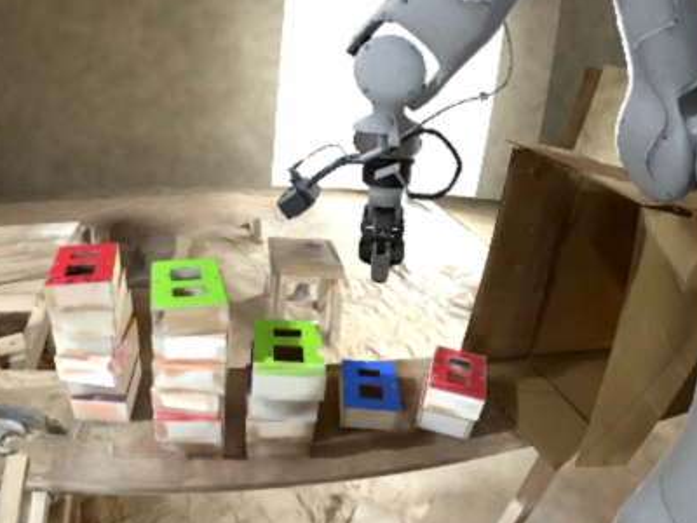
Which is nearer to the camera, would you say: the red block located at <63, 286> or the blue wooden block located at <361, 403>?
The red block is the nearer one.
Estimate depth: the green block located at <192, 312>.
About 467 mm from the camera.
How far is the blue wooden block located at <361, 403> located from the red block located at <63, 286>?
I'd say 415 mm.
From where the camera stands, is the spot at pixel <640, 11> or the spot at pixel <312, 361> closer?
Pretty sure it's the spot at pixel <640, 11>.
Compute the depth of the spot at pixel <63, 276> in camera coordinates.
That's 479 mm.
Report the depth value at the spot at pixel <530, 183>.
It's roughly 698 mm from the lens.
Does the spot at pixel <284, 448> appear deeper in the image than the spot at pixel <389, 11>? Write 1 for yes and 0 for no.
1
